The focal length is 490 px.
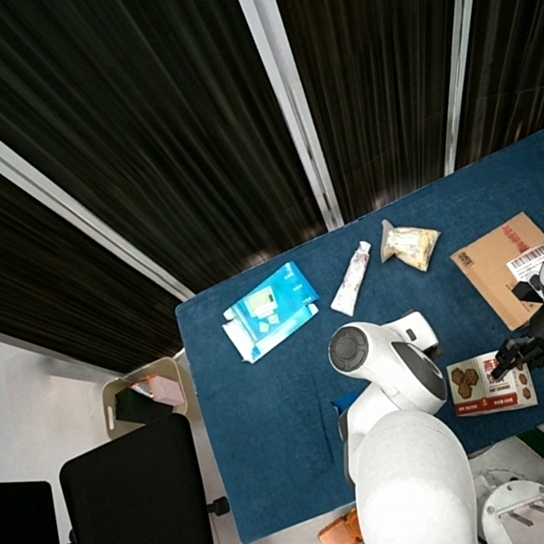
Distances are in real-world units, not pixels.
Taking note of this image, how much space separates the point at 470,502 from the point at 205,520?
112.9 cm

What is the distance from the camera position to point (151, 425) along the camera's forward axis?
4.873 feet

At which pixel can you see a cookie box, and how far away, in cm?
(470, 399), 94.8 cm

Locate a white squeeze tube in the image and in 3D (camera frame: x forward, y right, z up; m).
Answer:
(342,298), at (1.184, 0.171, -0.064)

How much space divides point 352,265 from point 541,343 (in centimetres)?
47.1

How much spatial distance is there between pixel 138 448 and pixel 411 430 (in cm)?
119.6

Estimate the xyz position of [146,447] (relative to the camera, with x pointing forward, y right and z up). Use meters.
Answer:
(1.462, -0.374, -0.524)

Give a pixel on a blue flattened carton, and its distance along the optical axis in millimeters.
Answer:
(254, 333), 1221 millimeters

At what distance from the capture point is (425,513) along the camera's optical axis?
0.380 m

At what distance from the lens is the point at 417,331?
81.5 centimetres

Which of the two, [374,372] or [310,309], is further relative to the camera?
[310,309]

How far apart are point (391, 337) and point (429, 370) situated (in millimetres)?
88

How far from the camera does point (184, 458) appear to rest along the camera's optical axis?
4.654ft

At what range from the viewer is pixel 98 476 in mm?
1471

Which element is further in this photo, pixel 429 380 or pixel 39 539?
pixel 39 539

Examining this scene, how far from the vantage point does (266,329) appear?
1.215 meters

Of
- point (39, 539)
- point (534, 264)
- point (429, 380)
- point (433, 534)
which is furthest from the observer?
point (39, 539)

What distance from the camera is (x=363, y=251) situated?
1.202 m

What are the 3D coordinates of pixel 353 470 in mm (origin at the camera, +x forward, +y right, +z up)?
(556, 93, -227)

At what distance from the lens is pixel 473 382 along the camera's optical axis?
94.6cm

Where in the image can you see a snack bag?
(409, 241)
